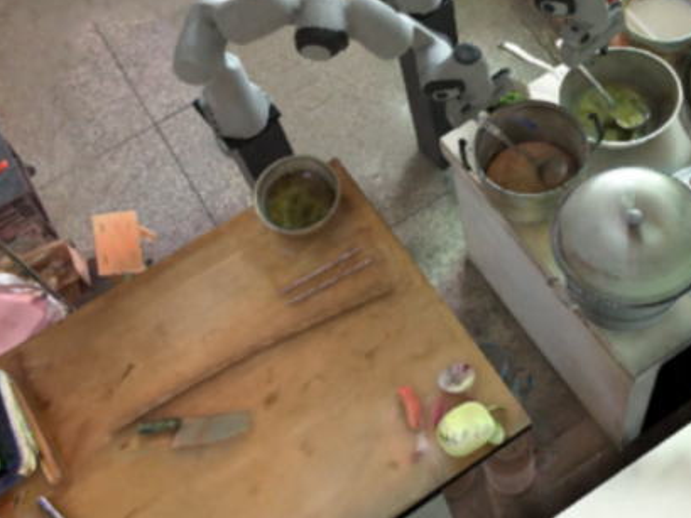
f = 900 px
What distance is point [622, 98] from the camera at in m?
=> It's 2.43 metres away.
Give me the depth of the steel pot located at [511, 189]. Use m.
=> Depth: 2.40 metres.
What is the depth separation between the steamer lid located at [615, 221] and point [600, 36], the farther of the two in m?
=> Looks like 0.34 metres.
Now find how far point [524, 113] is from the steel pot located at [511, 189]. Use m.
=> 0.21 metres or so.
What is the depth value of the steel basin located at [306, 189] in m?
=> I'd estimate 2.35 metres.
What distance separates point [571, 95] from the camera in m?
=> It's roughly 2.46 metres from the lens.
